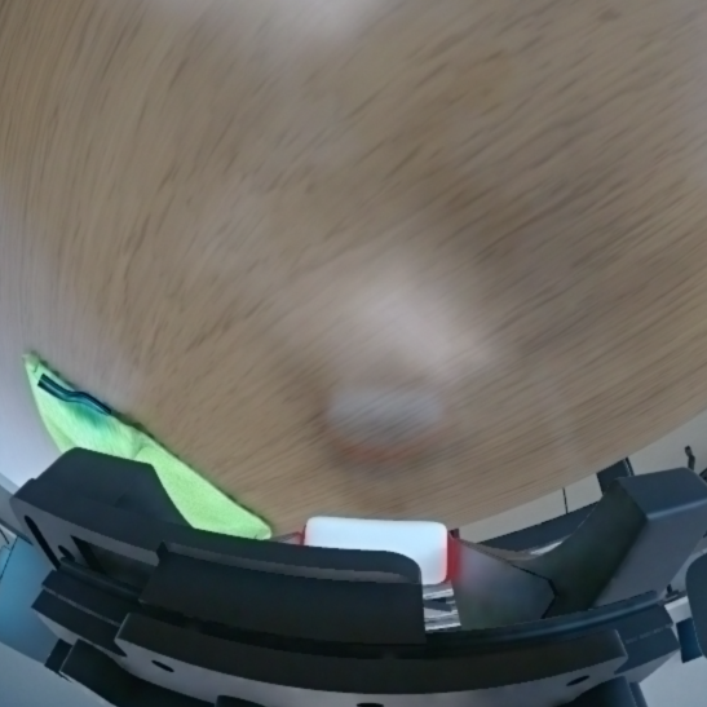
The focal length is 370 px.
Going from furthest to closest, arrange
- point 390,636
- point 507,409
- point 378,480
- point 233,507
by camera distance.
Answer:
point 233,507
point 378,480
point 507,409
point 390,636

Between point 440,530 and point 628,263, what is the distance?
0.11 metres

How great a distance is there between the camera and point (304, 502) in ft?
0.62

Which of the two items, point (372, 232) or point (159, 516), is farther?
point (372, 232)

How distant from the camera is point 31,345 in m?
0.13

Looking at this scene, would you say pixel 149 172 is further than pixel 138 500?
Yes

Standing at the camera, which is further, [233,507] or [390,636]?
[233,507]

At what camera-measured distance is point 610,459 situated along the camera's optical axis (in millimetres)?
142

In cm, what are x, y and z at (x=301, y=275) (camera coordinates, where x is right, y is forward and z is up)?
(-1.4, 9.6, 2.0)

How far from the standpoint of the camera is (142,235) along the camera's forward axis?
0.09 m

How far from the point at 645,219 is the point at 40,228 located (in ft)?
0.60

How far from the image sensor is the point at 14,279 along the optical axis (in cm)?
10.6

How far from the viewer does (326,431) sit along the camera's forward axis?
14.1cm

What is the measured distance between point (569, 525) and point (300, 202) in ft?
0.97

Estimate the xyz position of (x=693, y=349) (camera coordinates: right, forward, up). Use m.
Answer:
(0.123, 0.095, 0.000)

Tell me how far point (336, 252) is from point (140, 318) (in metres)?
0.07

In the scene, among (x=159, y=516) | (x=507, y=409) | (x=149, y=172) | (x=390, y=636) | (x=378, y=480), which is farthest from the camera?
(x=378, y=480)

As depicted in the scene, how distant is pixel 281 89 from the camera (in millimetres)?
64

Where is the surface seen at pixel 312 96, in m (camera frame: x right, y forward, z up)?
(-0.009, 0.065, 0.054)

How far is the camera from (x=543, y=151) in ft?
0.22

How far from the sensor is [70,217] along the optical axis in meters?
0.09

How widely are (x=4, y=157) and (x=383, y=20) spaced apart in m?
0.12
